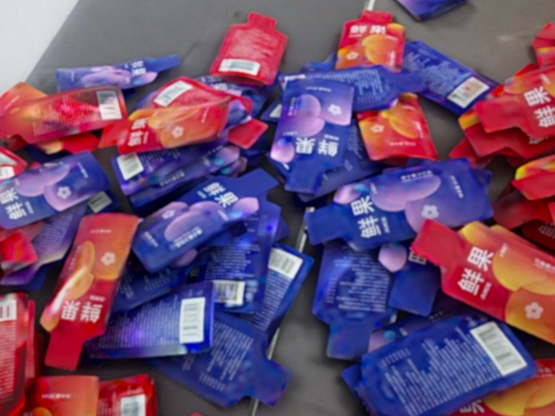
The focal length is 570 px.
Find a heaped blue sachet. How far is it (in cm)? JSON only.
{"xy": [394, 211], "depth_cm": 46.5}
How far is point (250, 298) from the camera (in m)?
0.471
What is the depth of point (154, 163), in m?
0.529
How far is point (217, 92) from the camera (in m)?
0.572
